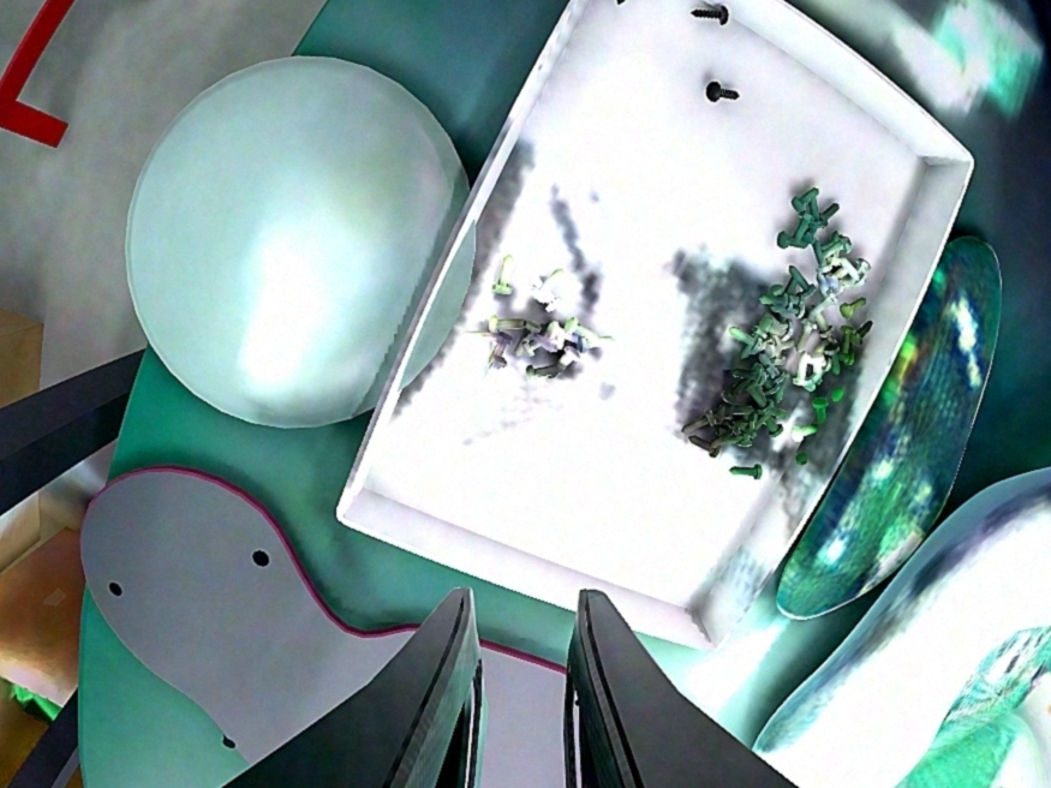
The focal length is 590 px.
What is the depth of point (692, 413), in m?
0.155
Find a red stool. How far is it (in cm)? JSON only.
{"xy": [13, 113], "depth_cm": 58.7}
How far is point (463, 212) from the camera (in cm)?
12.1
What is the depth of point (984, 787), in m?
0.192
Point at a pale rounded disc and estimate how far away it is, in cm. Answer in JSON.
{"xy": [279, 263], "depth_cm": 12.0}
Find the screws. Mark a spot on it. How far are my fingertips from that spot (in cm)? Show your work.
Where the fingertips would meet: at (522, 621), depth ≈ 9.5 cm
Screws: at (723, 434), depth ≈ 15.2 cm
Ahead = object depth - fingertip depth = 15.2 - 9.5 = 5.7 cm
Right of the fingertips ≈ 5.3 cm
Down from the fingertips ≈ -3.0 cm
Total distance = √(ahead² + right² + down²) = √(5.7² + 5.3² + (-3.0)²) = 8.3 cm
